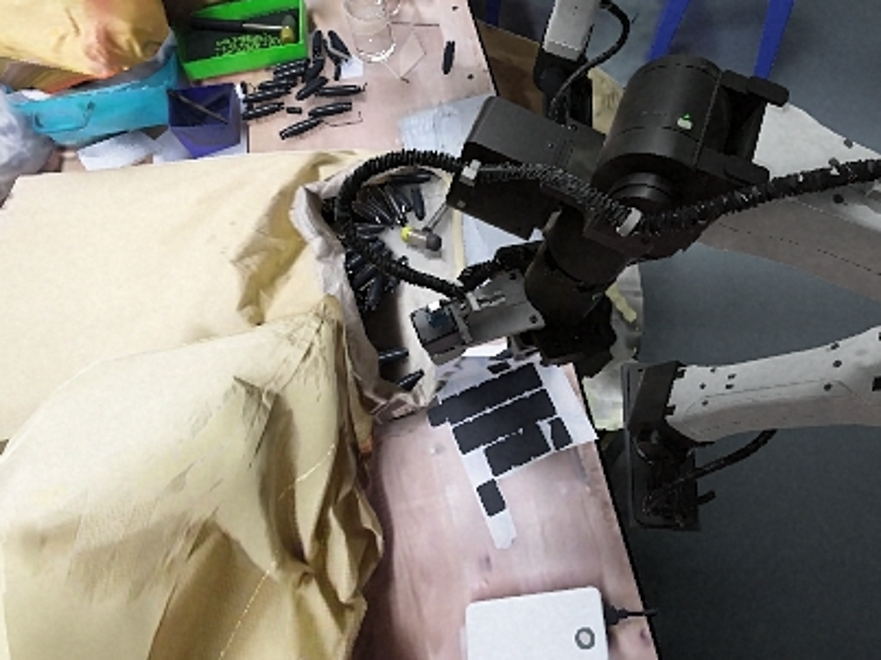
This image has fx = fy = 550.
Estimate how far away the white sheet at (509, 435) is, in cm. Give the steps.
True span ≈ 16.6 cm
Edges: (463, 461), (578, 399)
Span in pixels = √((578 - 463)² + (461 - 399)²) = 131 px
Depth = focal length × true span / span in pixels = 550 × 16.6 / 131 = 69.7 cm
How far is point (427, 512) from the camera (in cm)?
67.2
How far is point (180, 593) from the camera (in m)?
0.489
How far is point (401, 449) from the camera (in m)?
0.706
